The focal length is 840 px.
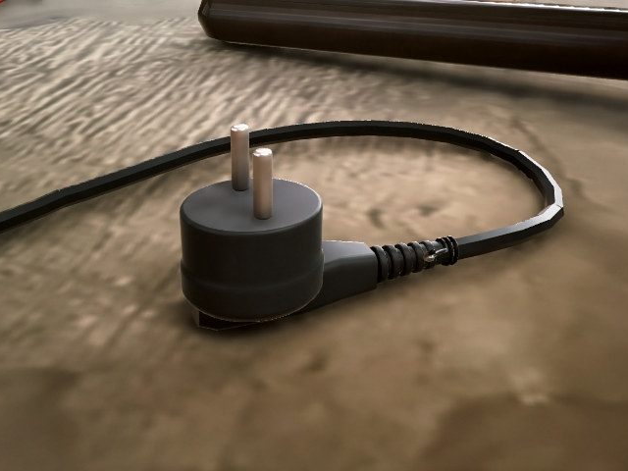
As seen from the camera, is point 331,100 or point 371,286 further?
point 331,100

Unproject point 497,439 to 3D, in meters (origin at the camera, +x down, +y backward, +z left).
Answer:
(0.042, -0.173, -0.038)

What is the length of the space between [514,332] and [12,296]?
5.04 inches

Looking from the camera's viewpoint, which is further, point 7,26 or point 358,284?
point 7,26

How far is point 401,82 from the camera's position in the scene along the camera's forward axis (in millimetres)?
381

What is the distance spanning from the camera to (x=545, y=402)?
184mm

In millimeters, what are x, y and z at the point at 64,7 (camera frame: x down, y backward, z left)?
(-136, -501, 149)

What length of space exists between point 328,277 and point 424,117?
151mm

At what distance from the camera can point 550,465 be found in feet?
0.55

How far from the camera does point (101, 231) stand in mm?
250

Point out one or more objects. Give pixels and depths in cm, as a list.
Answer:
- power cord (471, 245): 22.9 cm
- black power plug (236, 242): 18.8 cm

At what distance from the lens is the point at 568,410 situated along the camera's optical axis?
0.18 metres

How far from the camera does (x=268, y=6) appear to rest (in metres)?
0.40

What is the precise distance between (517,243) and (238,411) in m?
0.10

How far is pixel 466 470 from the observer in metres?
0.17

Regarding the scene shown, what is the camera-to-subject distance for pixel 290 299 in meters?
0.20

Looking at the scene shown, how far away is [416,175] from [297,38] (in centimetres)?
13.8

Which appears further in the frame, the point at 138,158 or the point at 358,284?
the point at 138,158
